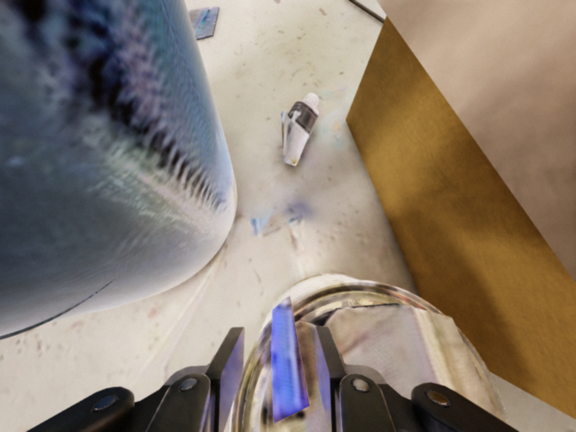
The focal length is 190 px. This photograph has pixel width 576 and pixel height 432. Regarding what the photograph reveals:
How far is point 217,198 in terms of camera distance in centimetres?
13.8

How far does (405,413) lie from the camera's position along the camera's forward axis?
51 mm

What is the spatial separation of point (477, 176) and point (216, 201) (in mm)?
167

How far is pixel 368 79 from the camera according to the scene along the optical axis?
0.184 metres

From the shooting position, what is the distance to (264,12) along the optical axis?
11.75 inches

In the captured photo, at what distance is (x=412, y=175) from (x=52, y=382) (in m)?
0.390

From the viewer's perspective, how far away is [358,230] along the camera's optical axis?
0.712 ft

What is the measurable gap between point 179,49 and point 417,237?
0.693 feet

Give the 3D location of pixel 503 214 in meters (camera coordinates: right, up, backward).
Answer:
(0.120, 0.001, -0.105)

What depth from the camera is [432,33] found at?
7.7cm

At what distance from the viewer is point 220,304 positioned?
0.200m

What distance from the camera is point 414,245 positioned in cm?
18.5

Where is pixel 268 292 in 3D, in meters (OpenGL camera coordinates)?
(-0.021, -0.081, -0.202)

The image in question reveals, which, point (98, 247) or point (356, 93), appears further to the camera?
point (356, 93)

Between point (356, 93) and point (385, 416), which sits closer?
point (385, 416)

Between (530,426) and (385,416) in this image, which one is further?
(530,426)

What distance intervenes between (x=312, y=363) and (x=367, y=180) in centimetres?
19.5
